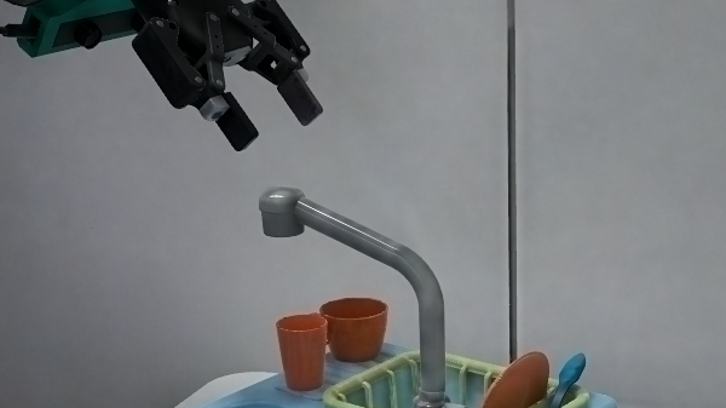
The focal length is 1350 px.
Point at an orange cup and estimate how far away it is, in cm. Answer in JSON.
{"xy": [367, 320], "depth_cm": 112.2}
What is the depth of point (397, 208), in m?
1.31
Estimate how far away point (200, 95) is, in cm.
93.7
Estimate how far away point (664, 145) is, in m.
1.19
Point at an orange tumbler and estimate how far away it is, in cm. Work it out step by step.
Pixel: (306, 350)
Edges: (301, 314), (301, 391)
Span in the image = 391 - 314 = 77 px
Actual span ≈ 6.4 cm
Distance from the camera = focal length × actual span / span in the image = 1350 × 6.4 / 77 = 112.2 cm
